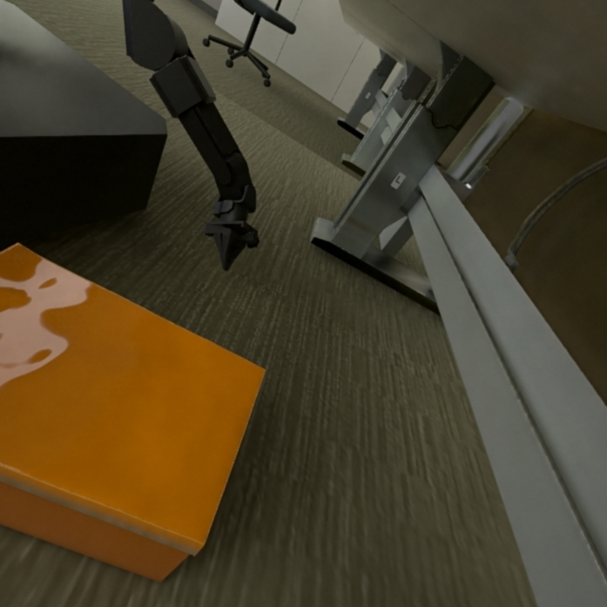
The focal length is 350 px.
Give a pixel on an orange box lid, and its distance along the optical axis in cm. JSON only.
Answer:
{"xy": [64, 388], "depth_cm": 40.7}

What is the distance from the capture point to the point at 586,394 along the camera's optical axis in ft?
1.211

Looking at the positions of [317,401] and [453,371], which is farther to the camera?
[453,371]

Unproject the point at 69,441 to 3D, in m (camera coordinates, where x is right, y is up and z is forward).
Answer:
(-0.240, -0.141, 0.373)

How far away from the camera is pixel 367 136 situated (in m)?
2.333

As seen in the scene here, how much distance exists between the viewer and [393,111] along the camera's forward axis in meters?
2.110

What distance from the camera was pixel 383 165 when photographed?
1.109m

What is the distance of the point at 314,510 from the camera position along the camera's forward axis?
0.622m

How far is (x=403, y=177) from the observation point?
1123mm

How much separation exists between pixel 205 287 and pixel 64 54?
628 millimetres

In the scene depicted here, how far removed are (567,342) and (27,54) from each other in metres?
1.189

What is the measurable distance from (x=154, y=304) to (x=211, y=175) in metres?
0.736

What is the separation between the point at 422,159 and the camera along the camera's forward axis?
1085 millimetres

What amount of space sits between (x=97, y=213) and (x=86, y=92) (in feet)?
0.820

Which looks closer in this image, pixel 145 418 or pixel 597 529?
pixel 597 529

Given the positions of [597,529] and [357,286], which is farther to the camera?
[357,286]

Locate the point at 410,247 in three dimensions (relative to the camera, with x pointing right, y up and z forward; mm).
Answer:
(595, 310, 1910)

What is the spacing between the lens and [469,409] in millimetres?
1083
